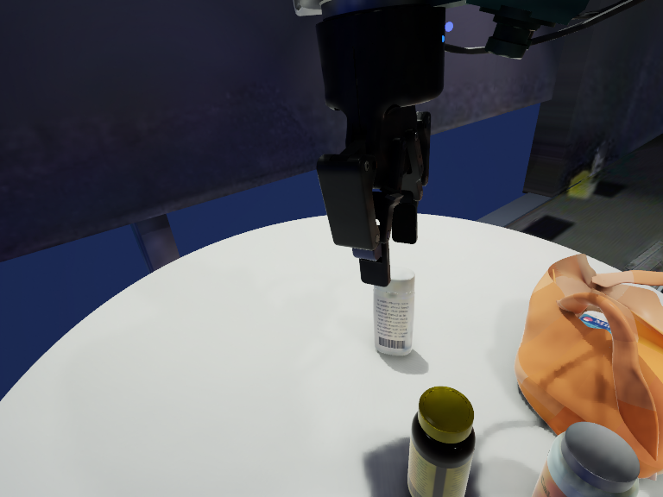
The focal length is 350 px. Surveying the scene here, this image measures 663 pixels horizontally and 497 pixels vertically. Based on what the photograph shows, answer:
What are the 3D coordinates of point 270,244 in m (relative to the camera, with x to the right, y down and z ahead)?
(-0.126, -0.008, 0.739)

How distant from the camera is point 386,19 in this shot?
0.173m

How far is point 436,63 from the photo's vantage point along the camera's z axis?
19.3cm

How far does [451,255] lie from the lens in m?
0.648

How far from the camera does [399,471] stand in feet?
1.055

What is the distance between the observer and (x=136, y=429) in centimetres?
38.2

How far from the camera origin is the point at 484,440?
13.39 inches

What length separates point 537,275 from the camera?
22.58 inches

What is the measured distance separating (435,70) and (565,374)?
303mm

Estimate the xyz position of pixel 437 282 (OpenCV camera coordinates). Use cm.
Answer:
(17.7, 5.7, 57.7)

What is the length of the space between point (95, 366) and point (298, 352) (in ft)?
0.878

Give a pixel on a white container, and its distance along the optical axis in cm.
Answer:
[395, 330], 42.2 cm

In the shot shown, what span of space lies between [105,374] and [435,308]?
1.493 feet

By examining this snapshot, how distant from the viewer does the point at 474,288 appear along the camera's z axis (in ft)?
1.821

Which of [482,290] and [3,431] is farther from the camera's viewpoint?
[482,290]

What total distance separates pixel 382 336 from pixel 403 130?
0.276 m

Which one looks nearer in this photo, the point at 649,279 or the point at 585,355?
the point at 585,355

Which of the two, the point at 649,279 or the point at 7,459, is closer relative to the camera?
the point at 7,459
